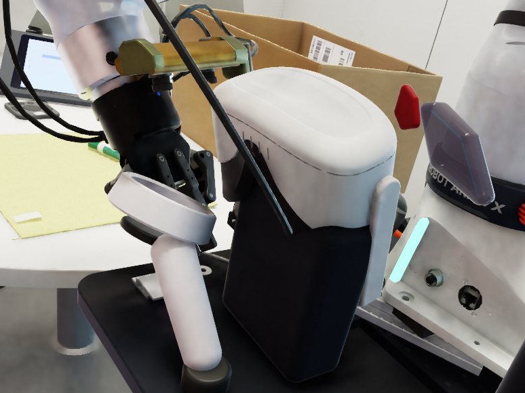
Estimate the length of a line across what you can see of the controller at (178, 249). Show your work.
True span ≈ 18.6 cm
Opposite edges: (151, 178), (229, 382)
Span in the image = sqrt((229 - 151)^2 + (382 - 178)^2) = 218 px
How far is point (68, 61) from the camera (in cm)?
49.3
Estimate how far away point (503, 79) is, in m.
0.43
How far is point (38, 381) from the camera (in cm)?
142.5
